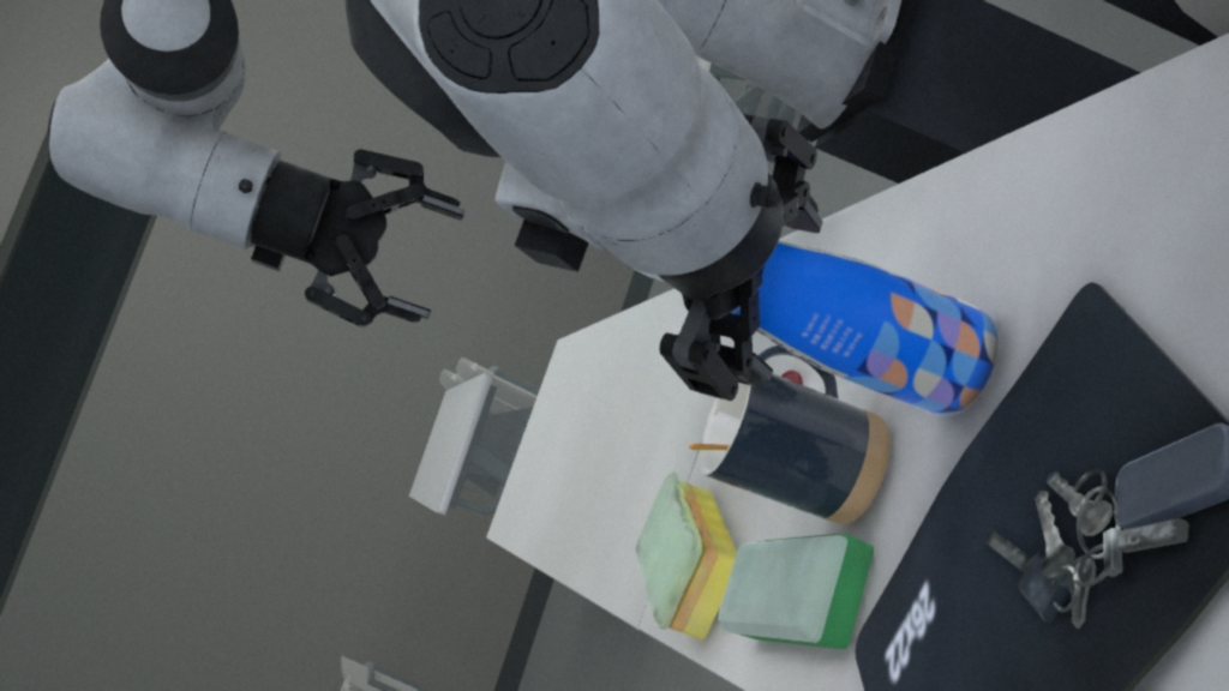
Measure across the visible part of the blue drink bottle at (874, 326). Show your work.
True size ≈ 6.7 cm
Edges: (852, 382), (896, 273)
Size in the image = √((896 − 852)² + (382 − 273)²) = 118 px
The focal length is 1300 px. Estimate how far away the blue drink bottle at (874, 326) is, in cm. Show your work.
Depth = focal length × true size ÷ size in the image = 1300 × 6.7 ÷ 118 = 73.8 cm
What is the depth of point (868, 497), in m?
0.835
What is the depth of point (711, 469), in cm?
86.1
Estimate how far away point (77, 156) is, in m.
1.039
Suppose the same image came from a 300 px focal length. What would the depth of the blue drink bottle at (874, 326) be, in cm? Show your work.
Depth = focal length × true size ÷ size in the image = 300 × 6.7 ÷ 118 = 17.0 cm
